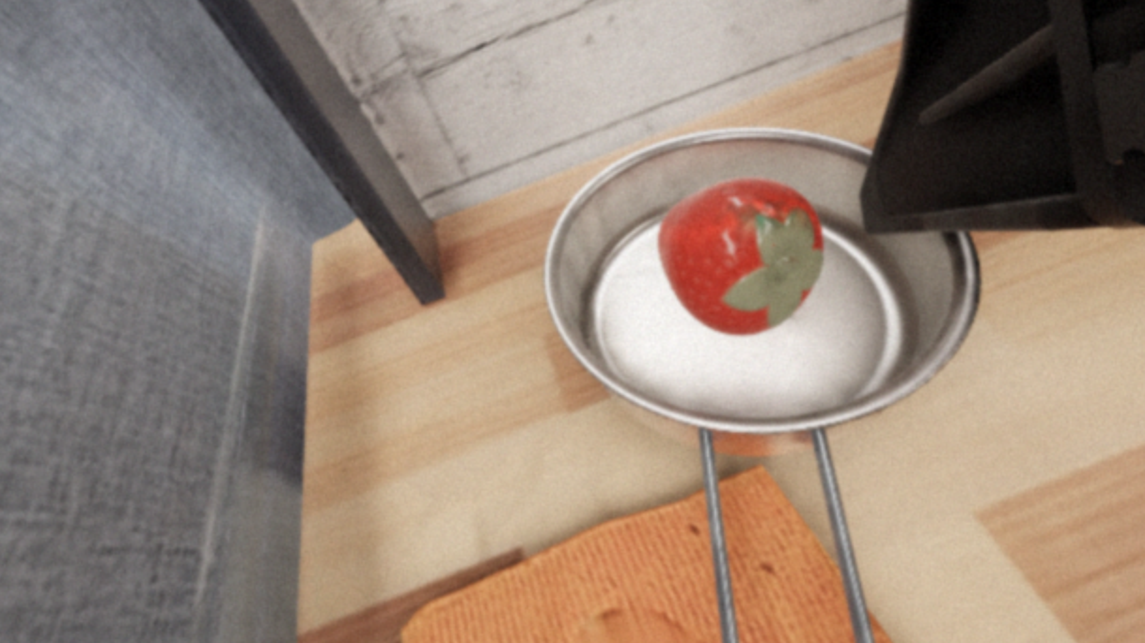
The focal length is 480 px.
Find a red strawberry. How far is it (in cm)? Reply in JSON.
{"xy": [762, 267], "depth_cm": 10.8}
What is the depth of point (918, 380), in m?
0.088
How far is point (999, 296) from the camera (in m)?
0.143
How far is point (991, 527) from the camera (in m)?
0.112
